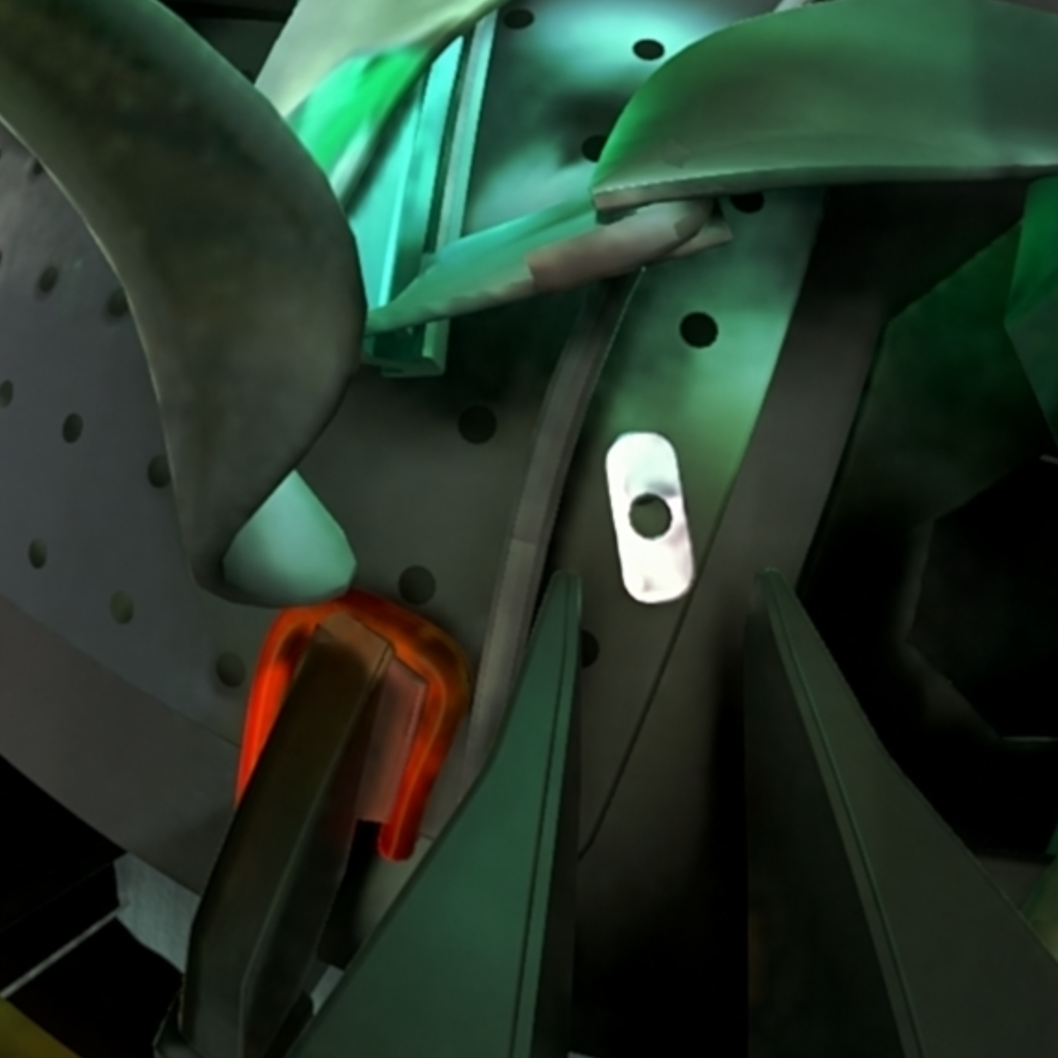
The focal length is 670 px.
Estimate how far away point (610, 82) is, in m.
0.097
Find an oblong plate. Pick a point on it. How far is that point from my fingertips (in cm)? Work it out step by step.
Where the fingertips would meet: pixel (665, 607), depth ≈ 8.0 cm
Oblong plate: pixel (656, 582), depth ≈ 9.1 cm
Ahead = object depth - fingertip depth = 9.1 - 8.0 = 1.1 cm
Right of the fingertips ≈ 0.0 cm
Down from the fingertips ≈ -0.2 cm
Distance = √(ahead² + right² + down²) = √(1.1² + 0.0² + (-0.2)²) = 1.1 cm
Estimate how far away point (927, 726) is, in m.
0.101
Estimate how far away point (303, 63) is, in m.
0.066
